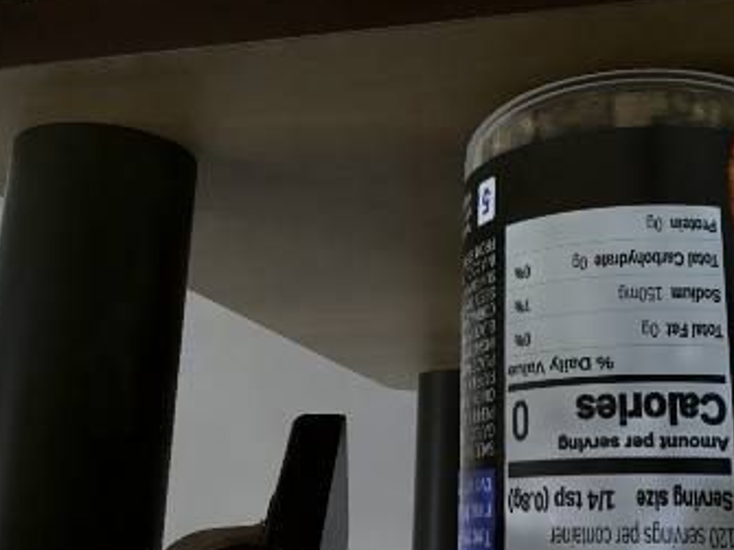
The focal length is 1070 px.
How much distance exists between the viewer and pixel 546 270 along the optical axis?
0.440 ft

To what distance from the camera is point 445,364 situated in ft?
1.206

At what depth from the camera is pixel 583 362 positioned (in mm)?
128

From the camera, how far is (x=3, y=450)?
0.515ft

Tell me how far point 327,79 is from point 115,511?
6.8 cm

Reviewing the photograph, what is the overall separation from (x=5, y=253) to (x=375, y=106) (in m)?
0.060

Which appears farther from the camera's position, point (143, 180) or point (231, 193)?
point (231, 193)

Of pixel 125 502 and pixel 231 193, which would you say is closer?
pixel 125 502

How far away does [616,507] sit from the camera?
0.123 metres

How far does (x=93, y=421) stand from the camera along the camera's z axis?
0.158 metres

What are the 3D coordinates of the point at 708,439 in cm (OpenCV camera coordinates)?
(4.0, 1.9, 12.2)

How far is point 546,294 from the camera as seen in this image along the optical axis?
13.3cm

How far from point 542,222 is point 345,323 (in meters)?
0.174

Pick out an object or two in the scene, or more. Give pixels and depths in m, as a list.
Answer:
- small bottle [715,321]: 0.126 m

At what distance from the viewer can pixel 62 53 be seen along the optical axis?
14.9 cm

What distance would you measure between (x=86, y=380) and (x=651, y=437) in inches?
3.20

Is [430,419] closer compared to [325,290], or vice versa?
[325,290]

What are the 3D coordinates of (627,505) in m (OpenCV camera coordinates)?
(0.030, 0.026, 0.122)
